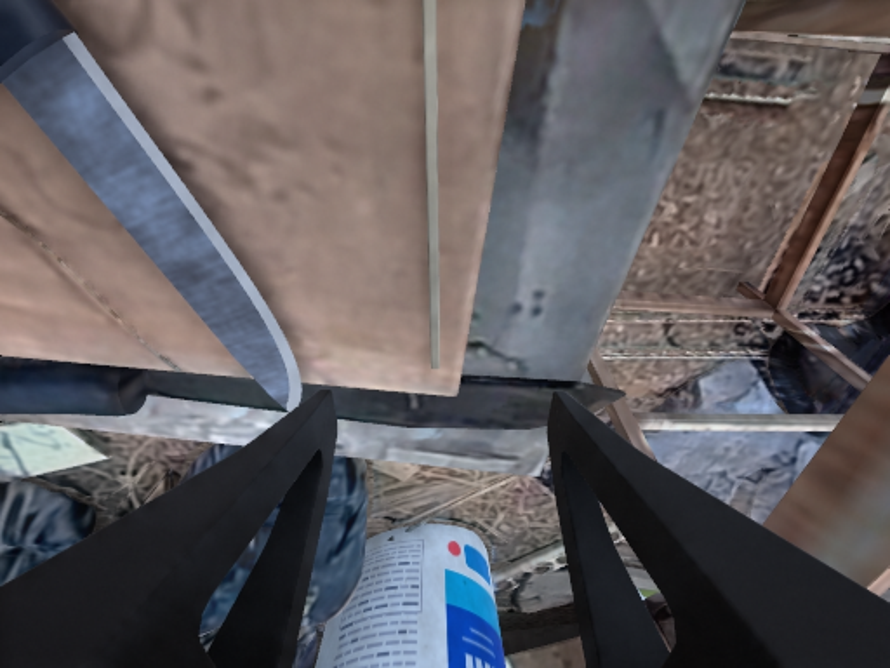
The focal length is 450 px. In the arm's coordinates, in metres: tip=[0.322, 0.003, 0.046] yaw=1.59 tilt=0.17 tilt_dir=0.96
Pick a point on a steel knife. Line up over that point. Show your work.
Steel knife: pixel (185, 232)
Going straight down, the gripper lands at: (422, 283)
Gap right in the image ≈ -0.074 m
Gap up in the image ≈ 0.022 m
Image right, in the arm's axes = (cos(yaw), sin(yaw)) = (cos(1.59), sin(1.59)) = (-0.019, 1.000)
Image up, in the arm's axes = (-sin(yaw), cos(yaw)) = (-1.000, -0.019)
Move = gap right × image right + gap up × image up = -0.074 × (-0.019, 1.000) + 0.022 × (-1.000, -0.019) = (-0.021, -0.074) m
Goal = tip + move = (0.322, 0.003) + (-0.021, -0.074) = (0.301, -0.071) m
Length of the move = √((-0.021)² + (-0.074)²) = 0.077 m
Lined up before the move (within 0.02 m)? 0.077 ≥ 0.02, so no
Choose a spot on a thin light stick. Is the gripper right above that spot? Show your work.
Thin light stick: pixel (428, 96)
Going straight down, the gripper lands at: (422, 283)
Gap right in the image ≈ 0.003 m
Gap up in the image ≈ 0.060 m
Image right, in the arm's axes = (cos(yaw), sin(yaw)) = (cos(1.59), sin(1.59)) = (-0.019, 1.000)
Image up, in the arm's axes = (-sin(yaw), cos(yaw)) = (-1.000, -0.019)
Move = gap right × image right + gap up × image up = 0.003 × (-0.019, 1.000) + 0.060 × (-1.000, -0.019) = (-0.060, 0.002) m
Goal = tip + move = (0.322, 0.003) + (-0.060, 0.002) = (0.262, 0.005) m
Length of the move = √((-0.060)² + 0.002²) = 0.060 m
Lined up (within 0.02 m)? 0.060 ≥ 0.02, so no
